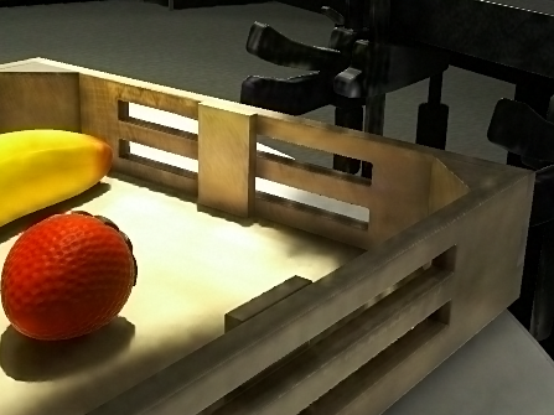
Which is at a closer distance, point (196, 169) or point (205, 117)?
point (205, 117)

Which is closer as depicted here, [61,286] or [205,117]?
[61,286]

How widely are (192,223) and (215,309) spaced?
82 millimetres

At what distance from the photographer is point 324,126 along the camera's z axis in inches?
15.42

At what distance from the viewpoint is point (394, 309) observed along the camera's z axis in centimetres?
28.0

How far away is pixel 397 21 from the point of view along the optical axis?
670 millimetres

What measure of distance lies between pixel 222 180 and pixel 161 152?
0.110 m

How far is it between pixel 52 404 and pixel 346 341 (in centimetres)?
9.1

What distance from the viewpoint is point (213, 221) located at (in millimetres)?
417

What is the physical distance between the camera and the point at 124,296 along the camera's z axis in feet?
1.013

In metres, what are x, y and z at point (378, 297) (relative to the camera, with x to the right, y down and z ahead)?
(0.038, 0.034, 0.351)

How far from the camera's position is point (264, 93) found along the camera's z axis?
25.90 inches

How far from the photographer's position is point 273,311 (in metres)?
0.234

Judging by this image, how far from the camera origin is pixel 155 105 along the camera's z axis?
1.460ft

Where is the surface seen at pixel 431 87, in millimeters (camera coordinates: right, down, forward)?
(121, -94, 724)

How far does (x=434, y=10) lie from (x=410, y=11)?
2.4cm

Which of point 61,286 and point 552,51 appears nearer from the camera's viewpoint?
point 61,286

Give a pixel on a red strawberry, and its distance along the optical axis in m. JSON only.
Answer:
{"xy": [57, 254], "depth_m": 0.294}
